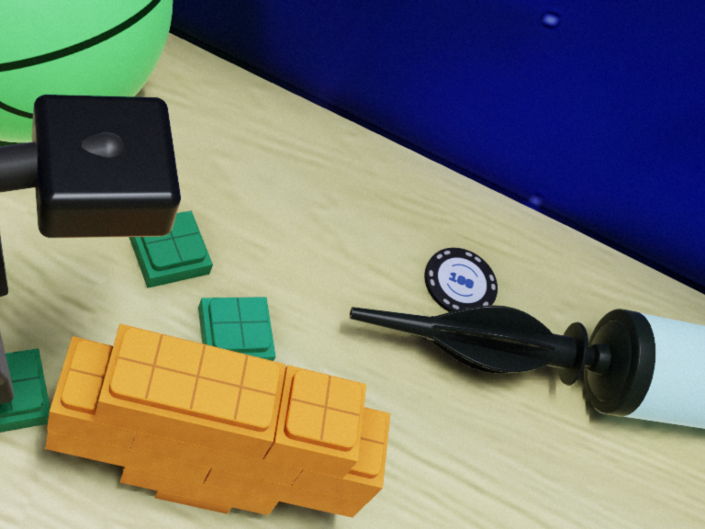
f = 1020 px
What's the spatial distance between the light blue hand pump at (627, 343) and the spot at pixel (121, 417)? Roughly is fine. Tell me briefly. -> Best guess: 25 centimetres.
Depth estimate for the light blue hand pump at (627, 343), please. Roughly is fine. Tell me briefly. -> It's roughly 49 centimetres from the lens.
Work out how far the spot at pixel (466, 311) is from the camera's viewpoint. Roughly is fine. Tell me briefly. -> 49 centimetres.
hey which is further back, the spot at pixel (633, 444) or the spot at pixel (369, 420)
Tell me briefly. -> The spot at pixel (633, 444) is the more distant one.
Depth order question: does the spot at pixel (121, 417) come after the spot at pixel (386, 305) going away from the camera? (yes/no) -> no
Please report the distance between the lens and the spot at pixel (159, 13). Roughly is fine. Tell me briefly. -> Looks like 45 centimetres.
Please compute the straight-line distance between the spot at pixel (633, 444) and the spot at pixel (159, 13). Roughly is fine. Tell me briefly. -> My estimate is 31 centimetres.
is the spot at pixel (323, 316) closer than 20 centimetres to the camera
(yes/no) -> no
